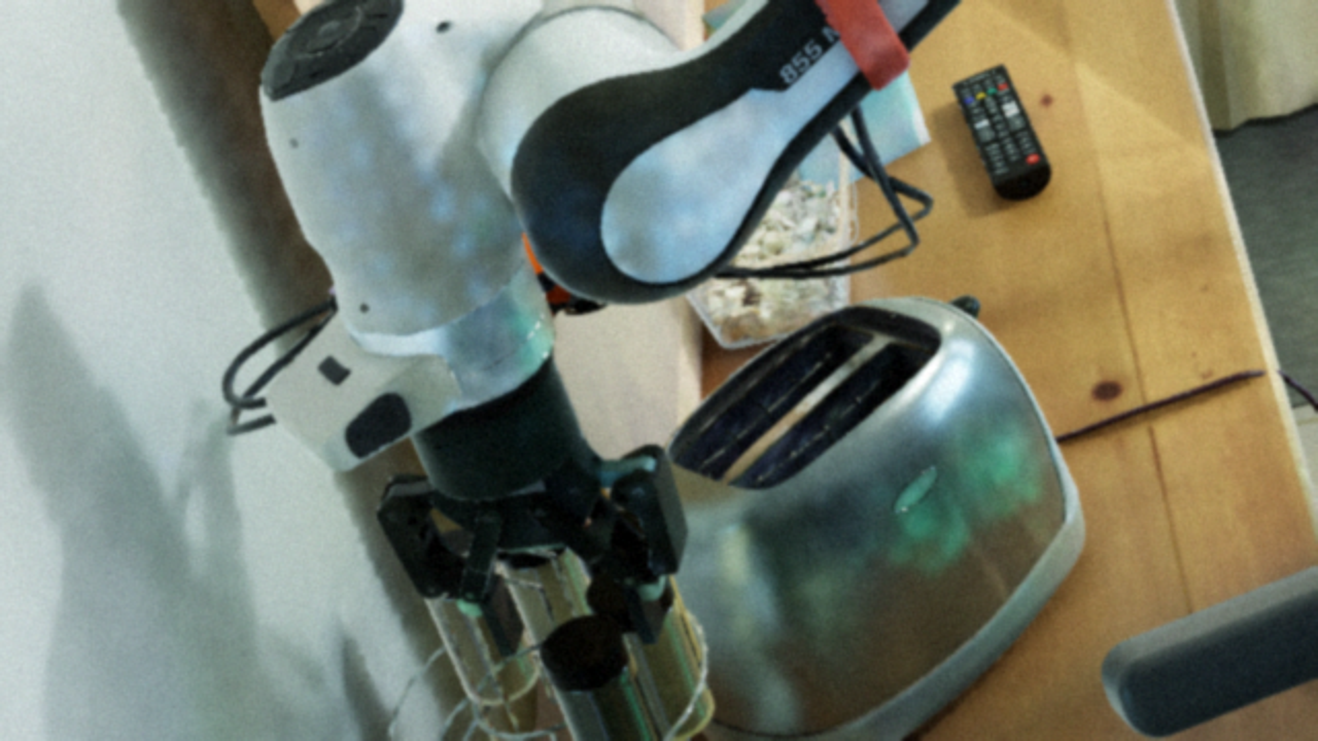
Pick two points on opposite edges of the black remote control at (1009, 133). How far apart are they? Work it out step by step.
Actual size: about 4.4 cm
Endpoints: (976, 147), (1031, 124)
Apparent size = sqrt((1031 - 976)^2 + (147 - 124)^2) = 60 px
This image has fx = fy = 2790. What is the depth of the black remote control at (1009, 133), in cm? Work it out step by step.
Distance from the camera = focal length * actual size / apparent size = 2790 * 4.4 / 60 = 204.6 cm
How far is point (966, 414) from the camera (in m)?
1.589
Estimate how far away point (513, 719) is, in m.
1.508
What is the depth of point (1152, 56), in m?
2.133
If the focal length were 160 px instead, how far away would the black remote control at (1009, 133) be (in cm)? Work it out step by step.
Distance from the camera = focal length * actual size / apparent size = 160 * 4.4 / 60 = 11.7 cm
